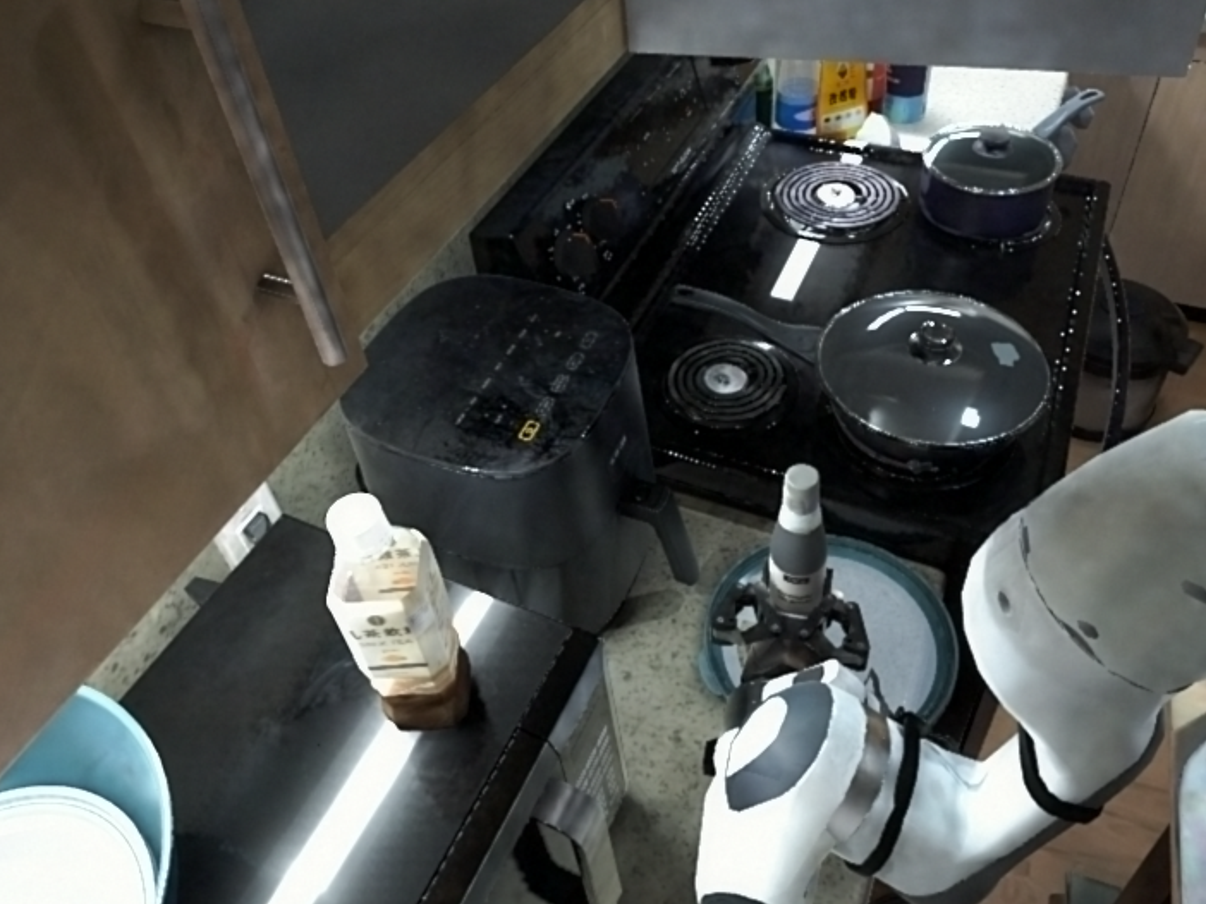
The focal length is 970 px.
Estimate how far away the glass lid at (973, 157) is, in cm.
134.4
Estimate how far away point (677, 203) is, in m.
1.417
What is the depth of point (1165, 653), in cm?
43.4
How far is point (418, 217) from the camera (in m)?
0.568
